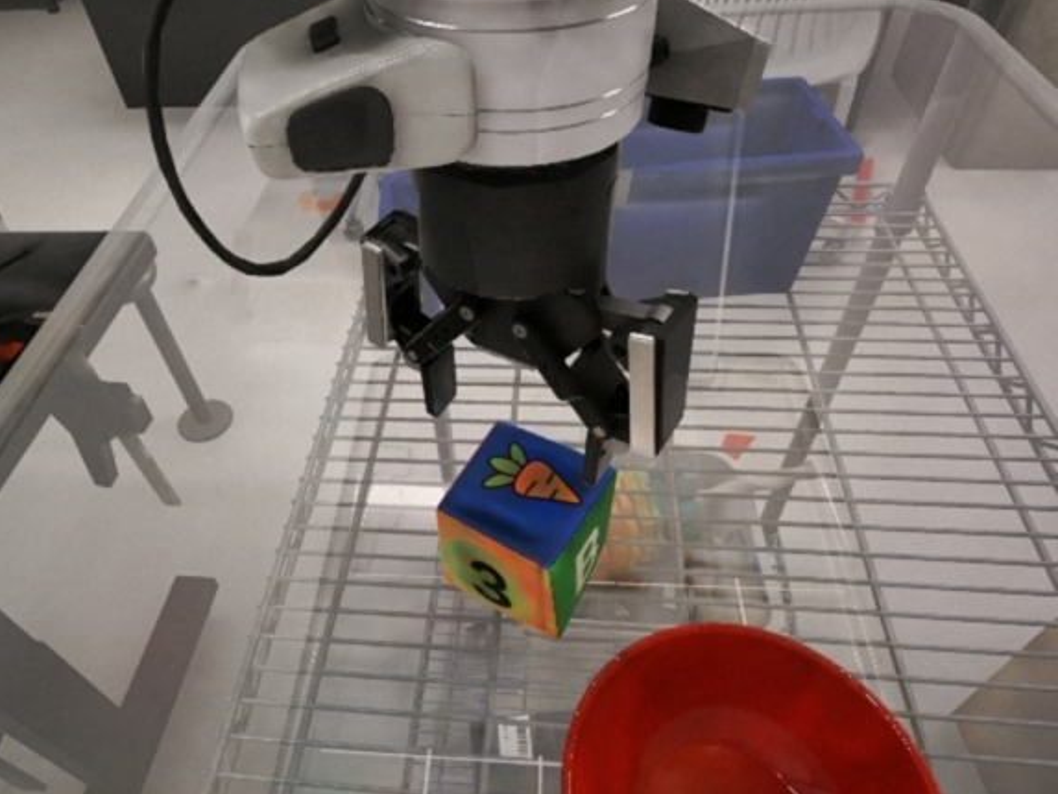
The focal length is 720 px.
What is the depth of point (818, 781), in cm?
34.9
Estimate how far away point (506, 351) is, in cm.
31.2
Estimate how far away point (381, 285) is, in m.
0.323
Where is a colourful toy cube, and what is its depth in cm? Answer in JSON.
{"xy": [534, 523], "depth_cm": 37.8}
